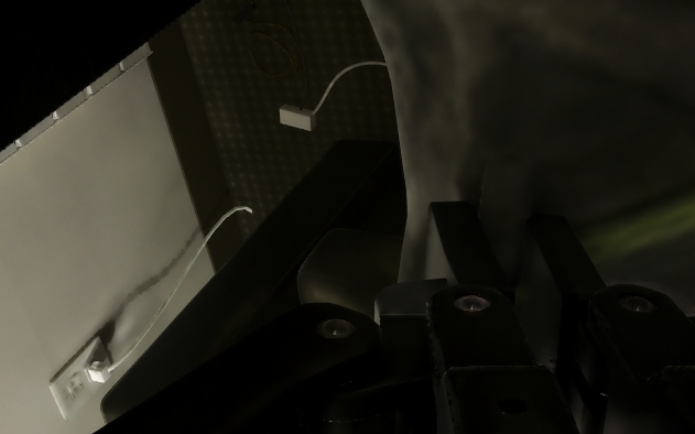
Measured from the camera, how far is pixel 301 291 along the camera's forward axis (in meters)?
1.24

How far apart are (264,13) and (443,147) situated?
1395 mm

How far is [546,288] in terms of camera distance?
14.4 cm

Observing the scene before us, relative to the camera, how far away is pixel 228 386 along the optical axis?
0.351 feet

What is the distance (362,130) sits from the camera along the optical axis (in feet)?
5.14

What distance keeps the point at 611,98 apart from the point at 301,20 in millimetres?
1378

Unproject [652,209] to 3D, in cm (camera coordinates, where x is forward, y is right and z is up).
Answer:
(15.9, 4.9, 0.1)

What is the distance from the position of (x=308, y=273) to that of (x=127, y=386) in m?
0.26

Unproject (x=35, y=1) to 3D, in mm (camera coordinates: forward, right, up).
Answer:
(918, -296, 204)

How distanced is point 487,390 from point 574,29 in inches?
3.00

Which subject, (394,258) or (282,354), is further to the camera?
(394,258)

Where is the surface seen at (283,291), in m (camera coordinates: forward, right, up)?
(1.255, -0.082, -0.096)

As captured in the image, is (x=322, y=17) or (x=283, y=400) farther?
(x=322, y=17)

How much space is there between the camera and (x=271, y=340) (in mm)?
116

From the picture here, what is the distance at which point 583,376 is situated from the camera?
0.14 metres

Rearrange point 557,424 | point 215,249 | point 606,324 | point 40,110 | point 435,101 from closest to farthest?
point 557,424, point 606,324, point 435,101, point 40,110, point 215,249

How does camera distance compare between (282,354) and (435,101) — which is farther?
(435,101)

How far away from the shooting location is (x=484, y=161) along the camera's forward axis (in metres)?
0.16

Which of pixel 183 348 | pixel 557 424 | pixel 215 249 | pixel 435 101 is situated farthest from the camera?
pixel 215 249

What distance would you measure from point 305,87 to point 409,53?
1399 millimetres

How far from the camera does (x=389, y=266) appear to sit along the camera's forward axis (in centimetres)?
117.7

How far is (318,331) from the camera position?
0.12 m

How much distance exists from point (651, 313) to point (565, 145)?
0.137ft
